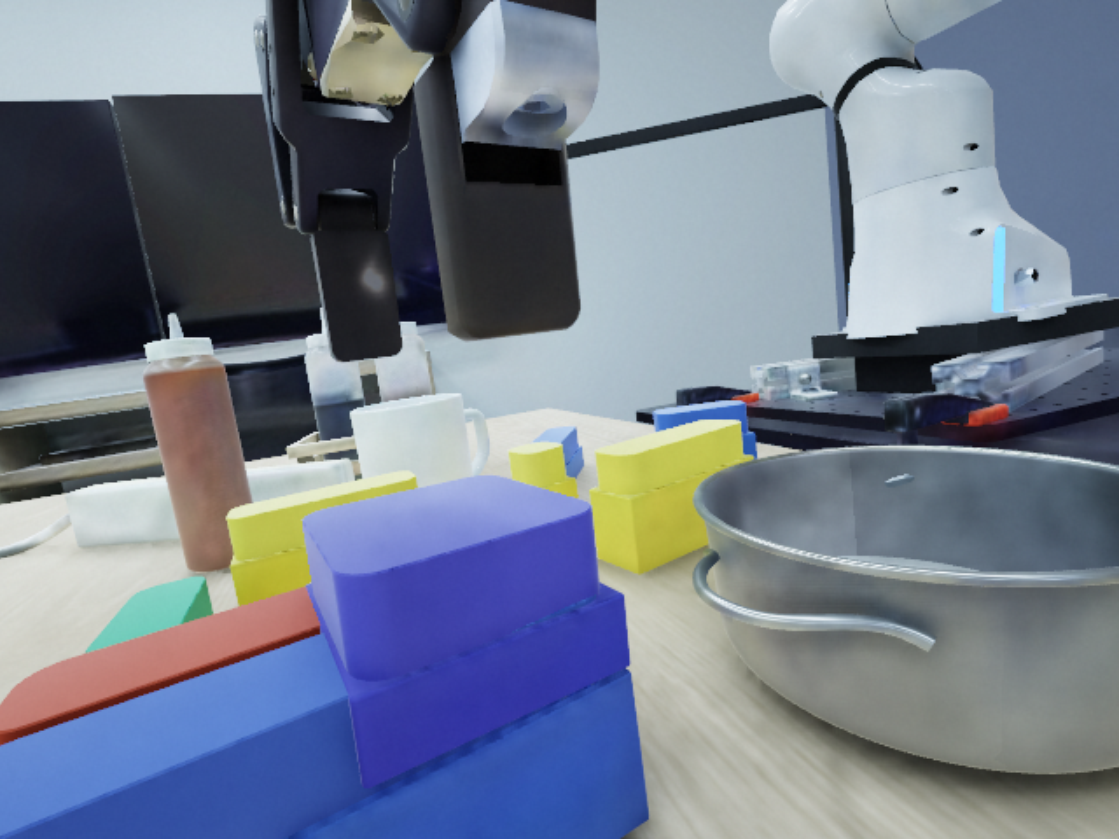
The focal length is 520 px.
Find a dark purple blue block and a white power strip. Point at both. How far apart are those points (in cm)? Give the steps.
Dark purple blue block: pixel (448, 624), depth: about 10.0 cm
White power strip: pixel (100, 513), depth: about 44.2 cm
Gap across the image: about 33.1 cm
Depth gap = 44.2 - 10.0 = 34.2 cm
Distance = sqrt(gap across the image^2 + depth gap^2) = sqrt(33.1^2 + 34.2^2) = 47.6 cm
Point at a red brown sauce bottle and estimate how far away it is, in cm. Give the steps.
Pixel: (214, 458)
Opposite edges: (180, 356), (224, 567)
Span in pixels = sqrt((224 - 180)^2 + (567 - 356)^2) = 216 px
Actual span: about 14.0 cm
Distance = focal length * actual span / span in pixels = 520 * 14.0 / 216 = 33.7 cm
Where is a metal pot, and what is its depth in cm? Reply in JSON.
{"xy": [878, 642], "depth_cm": 12.2}
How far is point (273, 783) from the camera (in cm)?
8.8
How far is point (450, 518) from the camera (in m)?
0.122
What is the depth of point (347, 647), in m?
0.097
